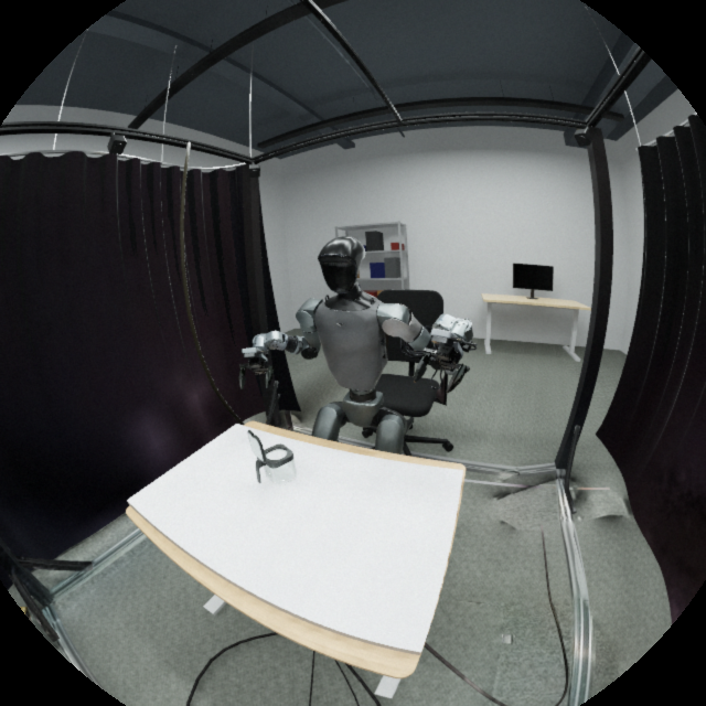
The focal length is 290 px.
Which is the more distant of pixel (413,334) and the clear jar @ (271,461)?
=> Farther: pixel (413,334)
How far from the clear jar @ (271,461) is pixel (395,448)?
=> That's roughly 433 mm.
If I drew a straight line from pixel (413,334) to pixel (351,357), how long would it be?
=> I get 196 mm.
